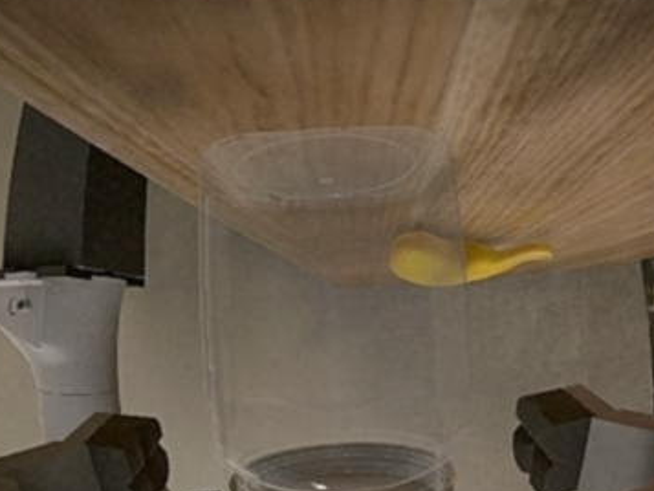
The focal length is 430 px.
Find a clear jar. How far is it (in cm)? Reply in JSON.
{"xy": [350, 383], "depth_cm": 11.0}
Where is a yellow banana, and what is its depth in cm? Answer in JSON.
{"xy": [488, 261], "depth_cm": 34.9}
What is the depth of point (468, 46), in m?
0.085
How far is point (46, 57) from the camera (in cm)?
7.4
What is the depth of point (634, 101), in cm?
10.5
